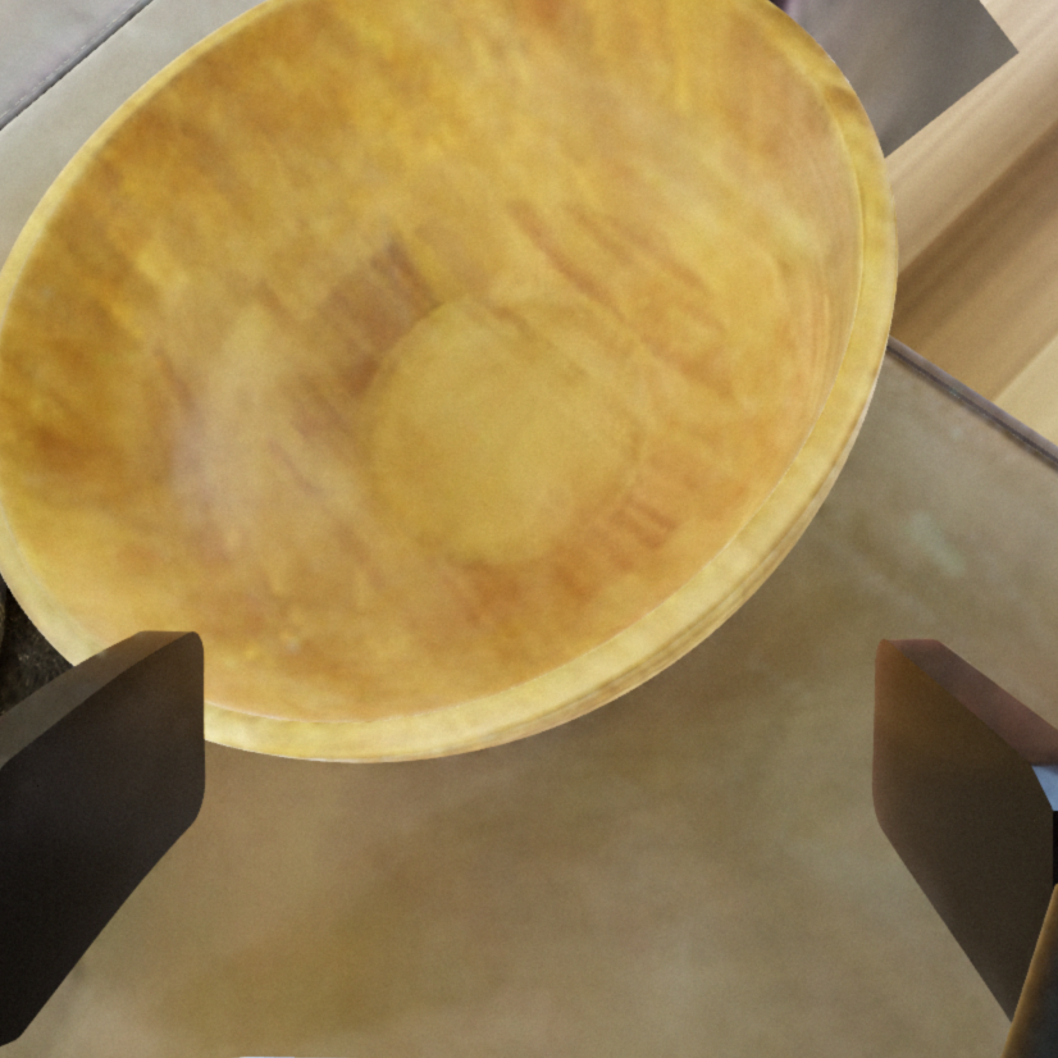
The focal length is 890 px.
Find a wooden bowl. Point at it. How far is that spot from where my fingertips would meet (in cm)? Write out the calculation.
Where the fingertips would meet: pixel (541, 685), depth ≈ 11.4 cm
Wooden bowl: pixel (628, 192), depth ≈ 35.7 cm
Ahead = object depth - fingertip depth = 35.7 - 11.4 = 24.3 cm
Right of the fingertips ≈ 2.5 cm
Down from the fingertips ≈ -13.0 cm
Distance = √(ahead² + right² + down²) = √(24.3² + 2.5² + (-13.0)²) = 27.7 cm
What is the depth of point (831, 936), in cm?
27.8
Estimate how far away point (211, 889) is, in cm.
32.6
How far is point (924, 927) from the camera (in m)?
0.273
